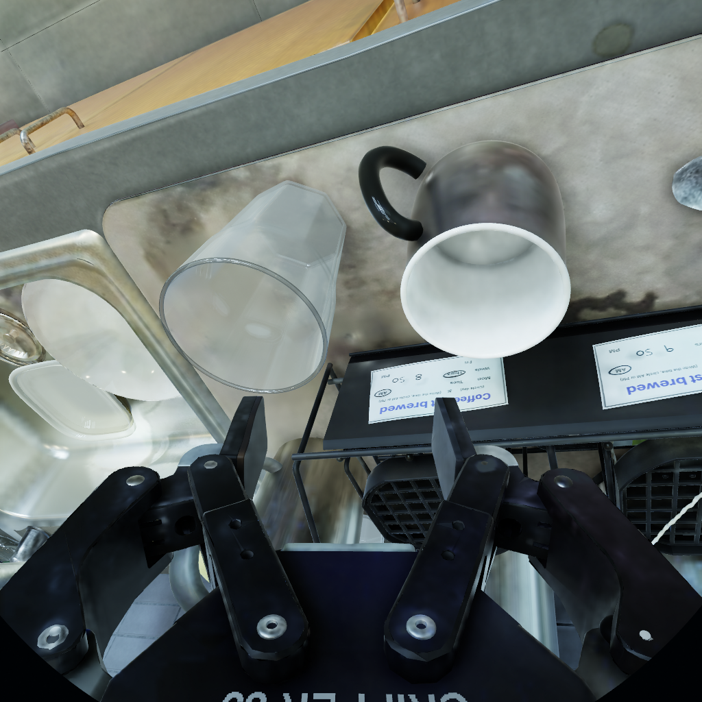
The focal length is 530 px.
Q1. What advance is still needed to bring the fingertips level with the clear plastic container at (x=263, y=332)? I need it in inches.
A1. approx. 6.1 inches

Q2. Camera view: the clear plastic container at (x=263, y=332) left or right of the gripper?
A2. left

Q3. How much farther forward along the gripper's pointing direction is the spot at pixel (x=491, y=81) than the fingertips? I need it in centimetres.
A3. approx. 15.9 centimetres

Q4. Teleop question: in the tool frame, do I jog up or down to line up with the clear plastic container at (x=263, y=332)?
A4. down

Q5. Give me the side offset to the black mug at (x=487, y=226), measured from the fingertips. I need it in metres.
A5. right 0.061 metres

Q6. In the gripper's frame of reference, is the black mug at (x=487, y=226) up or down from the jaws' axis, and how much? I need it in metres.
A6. up 0.053 metres

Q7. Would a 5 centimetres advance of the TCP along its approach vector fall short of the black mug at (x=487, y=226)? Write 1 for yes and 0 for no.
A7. 1

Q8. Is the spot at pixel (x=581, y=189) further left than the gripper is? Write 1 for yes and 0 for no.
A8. 0

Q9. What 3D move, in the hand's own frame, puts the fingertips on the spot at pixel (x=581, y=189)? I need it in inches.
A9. right 5.4 inches, up 2.3 inches, forward 6.4 inches

